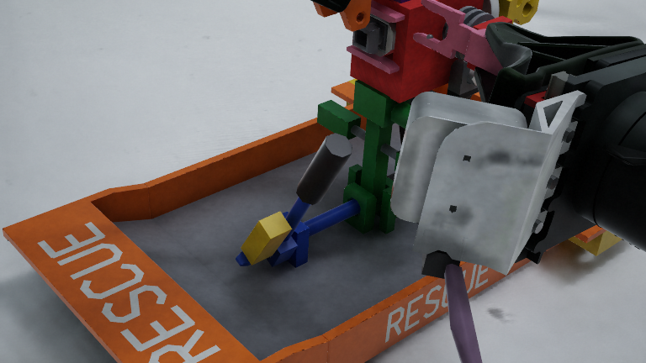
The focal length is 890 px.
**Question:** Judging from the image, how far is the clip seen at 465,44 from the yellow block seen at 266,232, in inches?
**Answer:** 6.0

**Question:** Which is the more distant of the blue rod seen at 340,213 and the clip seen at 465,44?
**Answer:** blue rod

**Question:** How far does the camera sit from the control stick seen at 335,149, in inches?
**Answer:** 18.4

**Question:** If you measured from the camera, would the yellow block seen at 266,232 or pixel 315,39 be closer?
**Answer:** yellow block seen at 266,232

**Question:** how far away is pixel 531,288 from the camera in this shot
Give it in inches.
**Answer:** 22.4

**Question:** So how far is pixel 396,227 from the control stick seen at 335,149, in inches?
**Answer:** 5.7

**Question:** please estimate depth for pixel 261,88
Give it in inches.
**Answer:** 30.5

